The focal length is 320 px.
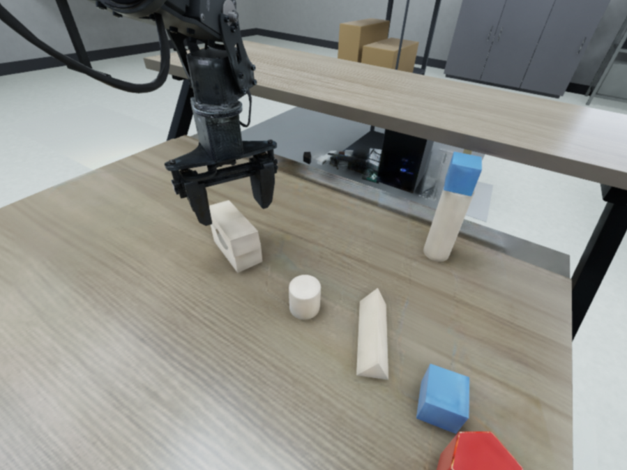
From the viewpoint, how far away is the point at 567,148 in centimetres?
29.3

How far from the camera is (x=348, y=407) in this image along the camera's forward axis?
0.803ft

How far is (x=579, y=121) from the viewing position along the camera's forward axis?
1.155ft

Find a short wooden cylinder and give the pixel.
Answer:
[305, 308]

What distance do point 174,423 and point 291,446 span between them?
8.5 cm

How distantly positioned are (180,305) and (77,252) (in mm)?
150

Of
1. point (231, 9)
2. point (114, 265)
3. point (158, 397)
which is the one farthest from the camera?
point (114, 265)

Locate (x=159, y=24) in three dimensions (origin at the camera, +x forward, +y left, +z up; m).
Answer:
(0.187, 0.088, 0.121)

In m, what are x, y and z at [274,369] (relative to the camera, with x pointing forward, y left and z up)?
(0.267, 0.031, -0.109)

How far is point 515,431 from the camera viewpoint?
23.3 centimetres

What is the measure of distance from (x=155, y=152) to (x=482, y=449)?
575mm

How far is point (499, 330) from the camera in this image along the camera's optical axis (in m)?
0.297

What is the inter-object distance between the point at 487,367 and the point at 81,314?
36.2 centimetres

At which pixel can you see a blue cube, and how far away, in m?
(465, 167), 0.290 m

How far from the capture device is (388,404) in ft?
0.810

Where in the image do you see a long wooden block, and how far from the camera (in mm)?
[238, 242], 318 mm

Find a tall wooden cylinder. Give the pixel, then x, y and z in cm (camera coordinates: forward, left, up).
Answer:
(447, 210), at (32.1, -13.7, 2.5)

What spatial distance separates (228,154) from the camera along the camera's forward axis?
290mm

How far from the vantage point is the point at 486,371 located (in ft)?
0.875

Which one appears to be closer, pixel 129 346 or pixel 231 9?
pixel 231 9

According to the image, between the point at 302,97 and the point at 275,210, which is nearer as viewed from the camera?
the point at 302,97
